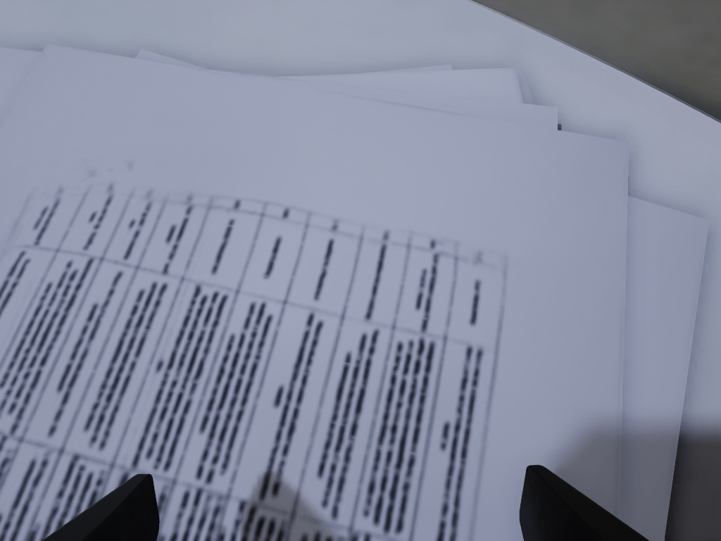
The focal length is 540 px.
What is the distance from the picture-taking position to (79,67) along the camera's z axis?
20.0 cm

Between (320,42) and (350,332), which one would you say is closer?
(350,332)

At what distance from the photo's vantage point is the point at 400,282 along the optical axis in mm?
166

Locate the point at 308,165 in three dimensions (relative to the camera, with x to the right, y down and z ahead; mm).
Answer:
(-18, -36, 183)

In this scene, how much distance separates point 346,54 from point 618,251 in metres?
0.129

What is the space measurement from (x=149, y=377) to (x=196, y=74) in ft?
0.366

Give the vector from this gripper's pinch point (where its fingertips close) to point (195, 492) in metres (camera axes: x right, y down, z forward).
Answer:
(-0.039, 0.013, 0.034)

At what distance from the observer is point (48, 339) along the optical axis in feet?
0.522

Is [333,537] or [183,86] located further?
[183,86]

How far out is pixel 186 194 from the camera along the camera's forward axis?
0.586 ft

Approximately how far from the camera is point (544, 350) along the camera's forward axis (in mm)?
157

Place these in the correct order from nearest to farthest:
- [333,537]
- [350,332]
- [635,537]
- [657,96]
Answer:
[635,537] → [333,537] → [350,332] → [657,96]

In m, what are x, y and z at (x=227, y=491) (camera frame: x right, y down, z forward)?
(-0.035, 0.058, 0.143)

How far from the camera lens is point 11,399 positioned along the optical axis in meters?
0.152

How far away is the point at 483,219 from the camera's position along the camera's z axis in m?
0.174

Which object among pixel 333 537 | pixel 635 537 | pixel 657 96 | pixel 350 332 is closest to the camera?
pixel 635 537

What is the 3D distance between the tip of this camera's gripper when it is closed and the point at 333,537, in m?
0.038

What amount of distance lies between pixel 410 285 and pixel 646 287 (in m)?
0.076

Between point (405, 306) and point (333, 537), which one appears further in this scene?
point (405, 306)

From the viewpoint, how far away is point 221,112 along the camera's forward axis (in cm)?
19.2

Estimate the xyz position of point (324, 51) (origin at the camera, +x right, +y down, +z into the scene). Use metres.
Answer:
(-0.014, -0.089, 0.219)

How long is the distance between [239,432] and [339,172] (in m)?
0.088

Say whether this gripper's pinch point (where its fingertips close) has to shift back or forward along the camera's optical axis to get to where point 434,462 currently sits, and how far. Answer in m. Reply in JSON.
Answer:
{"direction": "forward", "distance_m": 0.036}

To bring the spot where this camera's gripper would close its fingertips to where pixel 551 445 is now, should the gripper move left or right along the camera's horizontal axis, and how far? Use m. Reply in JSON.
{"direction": "right", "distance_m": 0.056}

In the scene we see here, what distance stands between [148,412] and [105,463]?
16 mm

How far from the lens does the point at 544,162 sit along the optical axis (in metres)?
0.183

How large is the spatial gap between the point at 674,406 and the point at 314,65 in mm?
174
